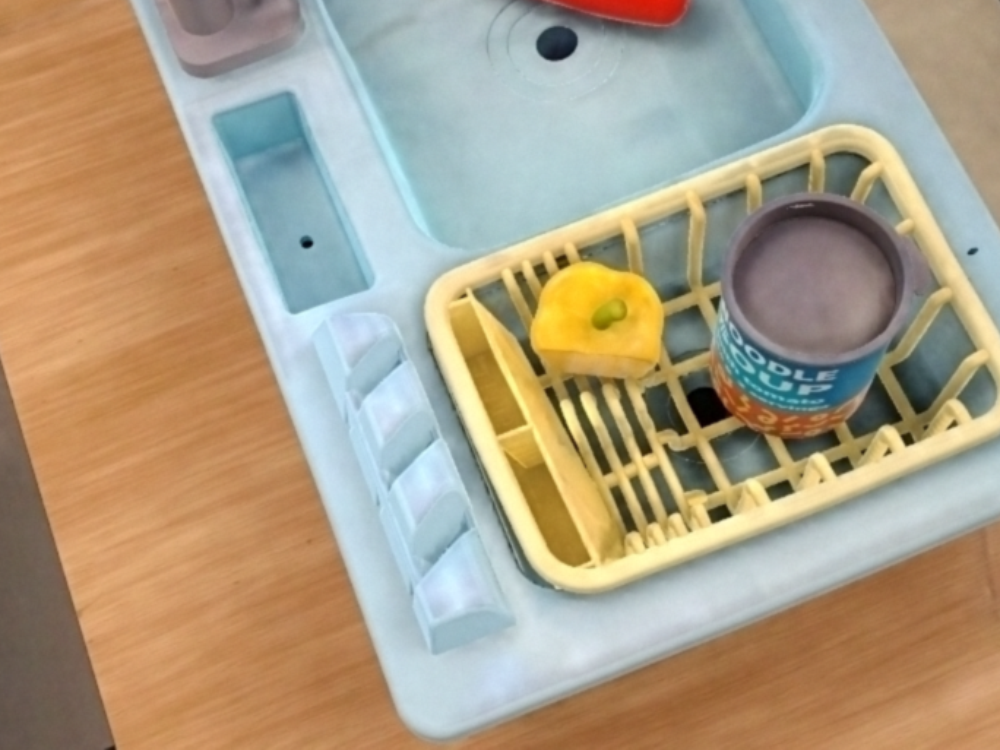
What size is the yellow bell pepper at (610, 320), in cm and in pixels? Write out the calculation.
Actual size: about 4.5 cm
Opposite edges: (536, 312), (662, 327)
Apparent size = sqrt((662 - 536)^2 + (327 - 312)^2) = 127 px
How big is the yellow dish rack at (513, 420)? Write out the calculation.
Actual size: about 18.6 cm
Opposite edges: (476, 451), (960, 265)
Apparent size = sqrt((960 - 476)^2 + (451 - 265)^2) = 519 px
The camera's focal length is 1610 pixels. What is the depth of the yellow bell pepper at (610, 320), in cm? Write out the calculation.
Distance = focal length * actual size / apparent size = 1610 * 4.5 / 127 = 57.0 cm
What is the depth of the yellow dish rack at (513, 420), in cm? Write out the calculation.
Distance = focal length * actual size / apparent size = 1610 * 18.6 / 519 = 57.7 cm
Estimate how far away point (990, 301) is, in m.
0.581
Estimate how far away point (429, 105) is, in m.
0.691
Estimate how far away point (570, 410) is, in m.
0.579
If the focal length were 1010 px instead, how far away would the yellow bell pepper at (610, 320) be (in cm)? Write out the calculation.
Distance = focal length * actual size / apparent size = 1010 * 4.5 / 127 = 35.8 cm
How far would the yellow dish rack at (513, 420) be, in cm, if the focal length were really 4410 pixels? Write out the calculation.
Distance = focal length * actual size / apparent size = 4410 * 18.6 / 519 = 158.0 cm
